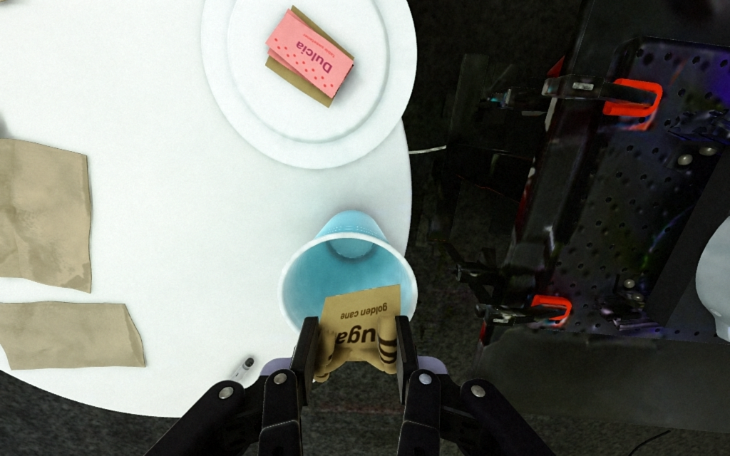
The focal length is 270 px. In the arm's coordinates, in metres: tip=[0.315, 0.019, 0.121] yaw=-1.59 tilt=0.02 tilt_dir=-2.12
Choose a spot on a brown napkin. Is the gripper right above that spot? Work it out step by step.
Brown napkin: at (48, 337)
Where the gripper would land: (357, 233)
Gap right in the picture ≈ -0.376 m
Gap up in the picture ≈ -0.133 m
Picture right, in the arm's axes = (cos(yaw), sin(yaw)) = (cos(-1.59), sin(-1.59)) = (-0.019, -1.000)
Picture up, in the arm's axes = (-sin(yaw), cos(yaw)) = (1.000, -0.019)
Move = gap right × picture right + gap up × picture up = -0.376 × (-0.019, -1.000) + (-0.133) × (1.000, -0.019) = (-0.126, 0.379) m
Target = tip + move = (0.315, 0.019) + (-0.126, 0.379) = (0.189, 0.398) m
Length of the move = √((-0.126)² + 0.379²) = 0.399 m
Lined up (within 0.02 m)? 0.399 ≥ 0.02, so no
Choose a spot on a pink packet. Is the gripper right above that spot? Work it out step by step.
Pink packet: at (324, 66)
Where the gripper would land: (357, 233)
Gap right in the picture ≈ -0.025 m
Gap up in the picture ≈ 0.153 m
Picture right, in the arm's axes = (cos(yaw), sin(yaw)) = (cos(-1.59), sin(-1.59)) = (-0.019, -1.000)
Picture up, in the arm's axes = (-sin(yaw), cos(yaw)) = (1.000, -0.019)
Move = gap right × picture right + gap up × picture up = -0.025 × (-0.019, -1.000) + 0.153 × (1.000, -0.019) = (0.153, 0.022) m
Target = tip + move = (0.315, 0.019) + (0.153, 0.022) = (0.468, 0.041) m
Length of the move = √(0.153² + 0.022²) = 0.155 m
Lined up (within 0.02 m)? 0.155 ≥ 0.02, so no
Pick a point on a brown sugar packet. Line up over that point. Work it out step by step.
Brown sugar packet: at (282, 73)
Where the gripper would land: (357, 233)
Gap right in the picture ≈ -0.063 m
Gap up in the picture ≈ 0.150 m
Picture right, in the arm's axes = (cos(yaw), sin(yaw)) = (cos(-1.59), sin(-1.59)) = (-0.019, -1.000)
Picture up, in the arm's axes = (-sin(yaw), cos(yaw)) = (1.000, -0.019)
Move = gap right × picture right + gap up × picture up = -0.063 × (-0.019, -1.000) + 0.150 × (1.000, -0.019) = (0.151, 0.060) m
Target = tip + move = (0.315, 0.019) + (0.151, 0.060) = (0.466, 0.079) m
Length of the move = √(0.151² + 0.060²) = 0.162 m
Lined up before the move (within 0.02 m)? 0.162 ≥ 0.02, so no
